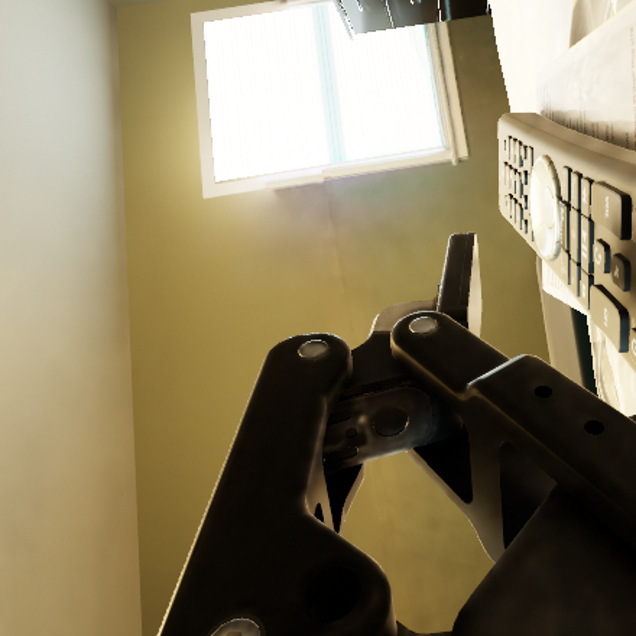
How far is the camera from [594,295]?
5.76 inches

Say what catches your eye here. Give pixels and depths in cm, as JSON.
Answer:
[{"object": "black remote control", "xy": [626, 250], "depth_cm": 12.6}]

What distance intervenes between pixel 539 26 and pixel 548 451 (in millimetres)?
787

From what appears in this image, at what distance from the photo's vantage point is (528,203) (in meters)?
0.21

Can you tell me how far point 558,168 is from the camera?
173 mm

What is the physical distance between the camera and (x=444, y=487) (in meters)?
0.11

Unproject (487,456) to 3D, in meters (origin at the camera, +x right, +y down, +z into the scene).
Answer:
(0.026, 0.019, 0.093)

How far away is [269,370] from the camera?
0.355 ft

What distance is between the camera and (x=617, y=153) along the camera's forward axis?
0.14 m

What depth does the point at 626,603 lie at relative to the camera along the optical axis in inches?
2.60

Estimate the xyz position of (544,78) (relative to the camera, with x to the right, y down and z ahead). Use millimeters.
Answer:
(103, -108, 251)

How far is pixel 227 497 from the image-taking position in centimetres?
8.8
